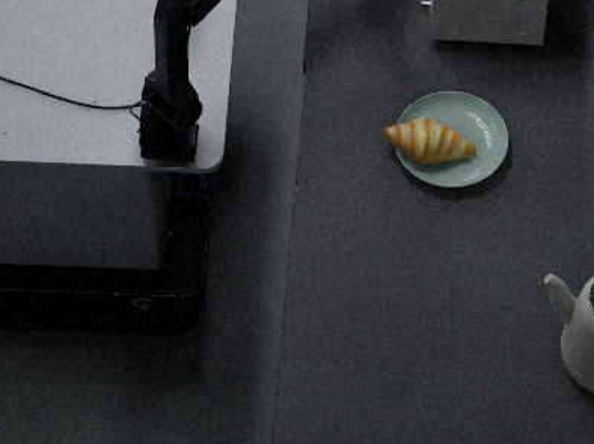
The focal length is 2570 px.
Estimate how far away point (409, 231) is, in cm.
431.3
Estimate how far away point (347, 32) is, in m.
4.534
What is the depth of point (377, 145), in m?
4.406
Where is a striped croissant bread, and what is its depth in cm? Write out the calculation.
Location: (442, 140)
Edge pixels: (393, 125), (462, 159)
Apparent size = √((462 - 393)² + (159 - 125)²) = 77 px
Actual size ≈ 13.2 cm
Distance = focal length × actual size / apparent size = 2570 × 13.2 / 77 = 440.6 cm
